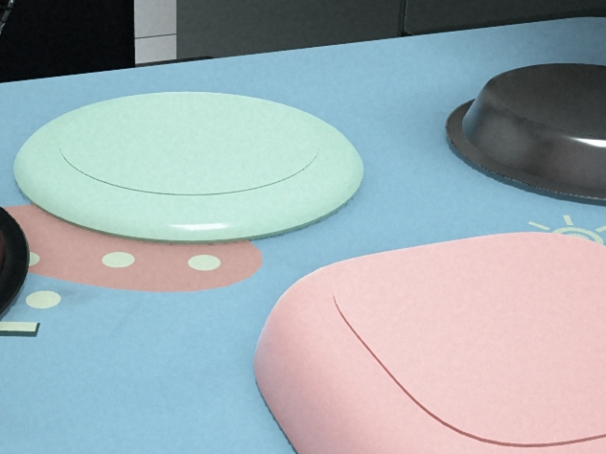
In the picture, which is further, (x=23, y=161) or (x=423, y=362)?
(x=23, y=161)

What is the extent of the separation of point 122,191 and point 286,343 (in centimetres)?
12.4

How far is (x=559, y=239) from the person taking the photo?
1.151 ft

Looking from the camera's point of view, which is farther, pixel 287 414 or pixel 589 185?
pixel 589 185

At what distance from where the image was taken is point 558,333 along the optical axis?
0.993 feet

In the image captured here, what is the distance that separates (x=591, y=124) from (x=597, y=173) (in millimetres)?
23

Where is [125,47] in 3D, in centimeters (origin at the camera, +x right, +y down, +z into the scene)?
(-12.9, -13.0, 82.5)

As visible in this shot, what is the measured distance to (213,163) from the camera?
43.2cm

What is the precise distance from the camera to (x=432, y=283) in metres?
0.323

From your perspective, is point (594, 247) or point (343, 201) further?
point (343, 201)

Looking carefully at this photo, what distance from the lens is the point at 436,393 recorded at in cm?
27.6

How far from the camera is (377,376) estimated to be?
283 millimetres

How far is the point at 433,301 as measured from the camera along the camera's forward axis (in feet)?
1.031

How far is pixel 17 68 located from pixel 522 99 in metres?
0.433

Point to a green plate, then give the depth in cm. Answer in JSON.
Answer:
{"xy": [202, 176], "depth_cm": 42.0}

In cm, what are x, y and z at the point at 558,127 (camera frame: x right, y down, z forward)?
(9.9, -3.9, 45.2)

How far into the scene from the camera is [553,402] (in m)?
0.275

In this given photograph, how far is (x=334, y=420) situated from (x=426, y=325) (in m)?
0.039
